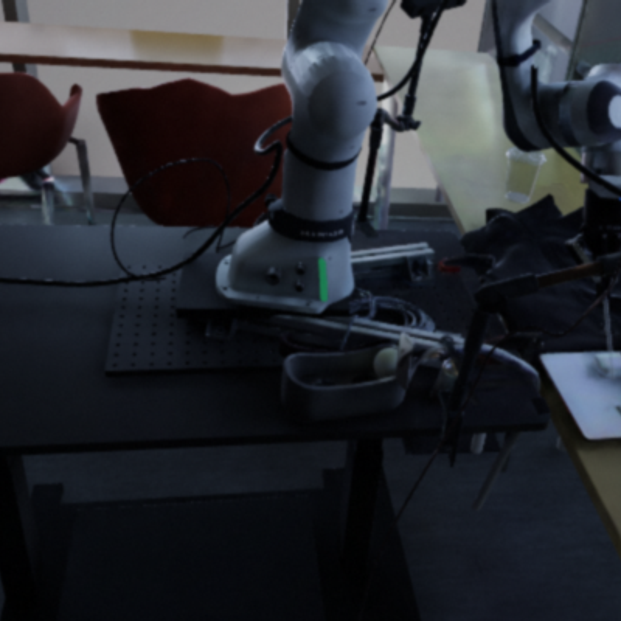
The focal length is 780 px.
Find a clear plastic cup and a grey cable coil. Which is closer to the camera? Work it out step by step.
Clear plastic cup: pixel (522, 190), depth ≈ 186.2 cm
Grey cable coil: pixel (430, 326), depth ≈ 127.8 cm
Comparison: 127.8 < 186.2
Closer to the camera: grey cable coil
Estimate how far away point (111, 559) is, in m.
1.51
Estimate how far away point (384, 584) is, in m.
1.65
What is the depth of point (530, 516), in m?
1.98
